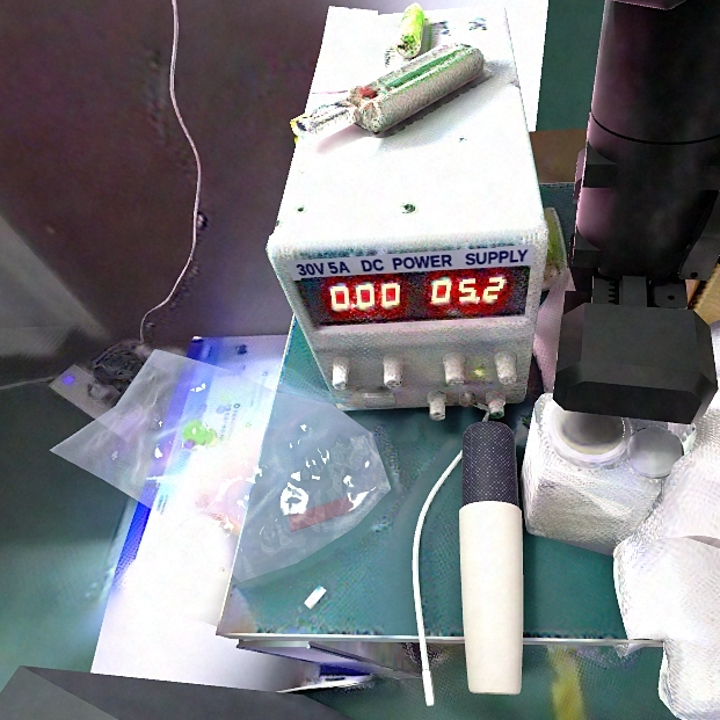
Looking at the clear plastic bag near column 300, row 496, how wide is it?
A: 21.6cm B: 10.4cm C: 5.0cm D: 44.9cm

B

the depth at the clear plastic bag near column 300, row 496?
A: 56.4cm B: 15.2cm C: 108.7cm D: 29.2cm

D

Length of the microphone near column 499, row 630?
A: 65.6cm B: 30.0cm C: 13.7cm

C

What depth does the camera see the microphone near column 499, row 630 at?
A: 38.6cm B: 62.8cm C: 14.6cm D: 23.8cm

D

